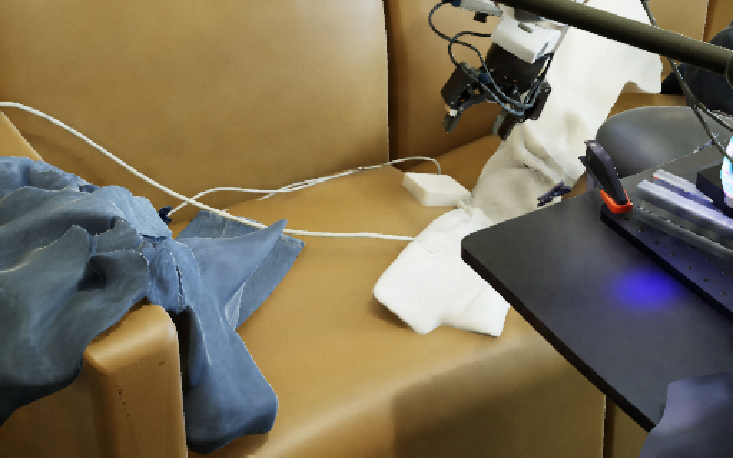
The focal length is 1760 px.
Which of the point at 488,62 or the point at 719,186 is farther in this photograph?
the point at 488,62

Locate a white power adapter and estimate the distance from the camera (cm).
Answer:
[448,186], 247.7 cm

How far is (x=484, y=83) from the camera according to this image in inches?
92.40

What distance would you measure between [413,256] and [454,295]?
0.098 metres

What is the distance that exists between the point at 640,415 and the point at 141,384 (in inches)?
20.63

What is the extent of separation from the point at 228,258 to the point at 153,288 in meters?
0.205

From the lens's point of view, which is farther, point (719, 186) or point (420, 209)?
point (420, 209)

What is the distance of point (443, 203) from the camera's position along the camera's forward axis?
2.458 metres

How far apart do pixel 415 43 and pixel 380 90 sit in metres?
0.084

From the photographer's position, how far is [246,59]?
237.4 centimetres

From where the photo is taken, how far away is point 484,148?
2.615 meters

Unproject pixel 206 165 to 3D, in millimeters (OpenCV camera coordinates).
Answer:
(-218, -87, 2404)

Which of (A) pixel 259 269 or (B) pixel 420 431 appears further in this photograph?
(A) pixel 259 269

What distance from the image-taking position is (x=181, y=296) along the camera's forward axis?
6.258 ft

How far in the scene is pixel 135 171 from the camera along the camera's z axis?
2297 mm

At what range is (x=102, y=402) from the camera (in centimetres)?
183.5

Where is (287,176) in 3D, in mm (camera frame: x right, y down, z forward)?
(-113, -74, 2496)

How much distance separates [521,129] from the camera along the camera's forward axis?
99.16 inches
